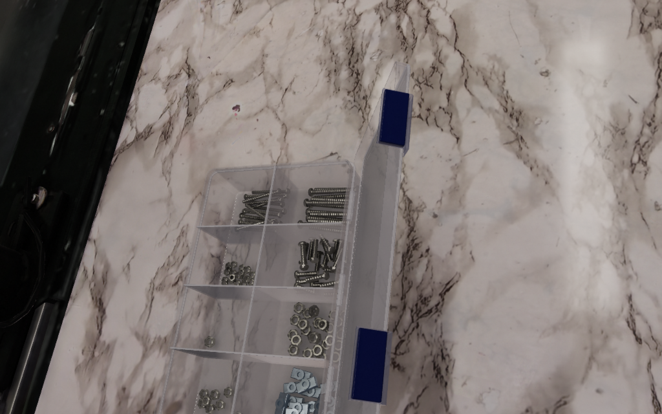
The clear plastic compartment box at 237,257 is at a depth of 19.4 inches.
Of the two, the surface at 433,336 and the surface at 101,231, the farther is the surface at 101,231.
Comparing the surface at 368,65 and the surface at 446,337, the more distant object is the surface at 368,65.
Along the camera's viewing axis, the surface at 347,23 is 21.5 inches out.
Between the surface at 578,218 and the surface at 19,353, the one that comes first in depth is the surface at 578,218.
